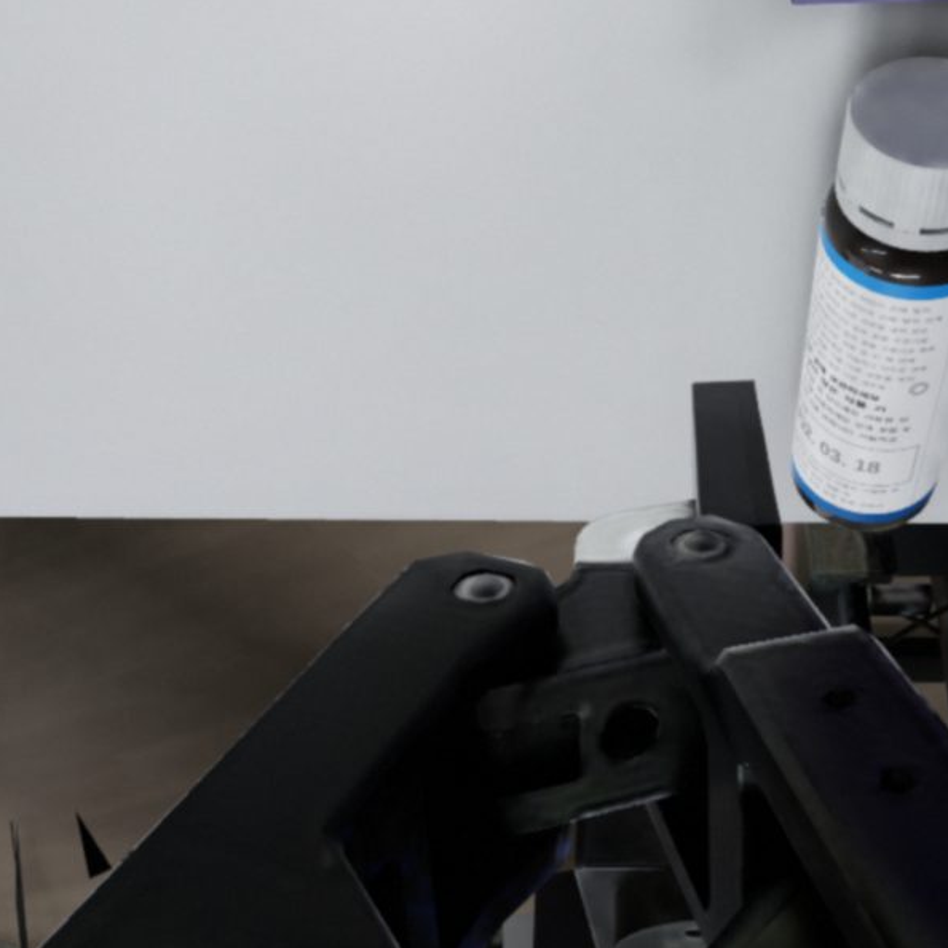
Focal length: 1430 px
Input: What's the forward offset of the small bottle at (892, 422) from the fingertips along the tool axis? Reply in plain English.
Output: Estimated 34mm.
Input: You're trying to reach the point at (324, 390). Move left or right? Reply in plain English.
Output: I'm going with left.
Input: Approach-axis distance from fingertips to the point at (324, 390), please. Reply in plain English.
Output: 66mm in the pointing direction.
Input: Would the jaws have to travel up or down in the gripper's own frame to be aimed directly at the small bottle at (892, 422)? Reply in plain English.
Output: The gripper should go down.
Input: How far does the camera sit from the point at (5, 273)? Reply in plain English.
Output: The point at (5, 273) sits about 217mm away.
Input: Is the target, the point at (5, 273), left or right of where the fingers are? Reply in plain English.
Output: Confirmed: left.
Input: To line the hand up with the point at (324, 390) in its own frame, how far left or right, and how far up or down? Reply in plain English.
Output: It's 87mm left and 20mm down in the gripper's frame.
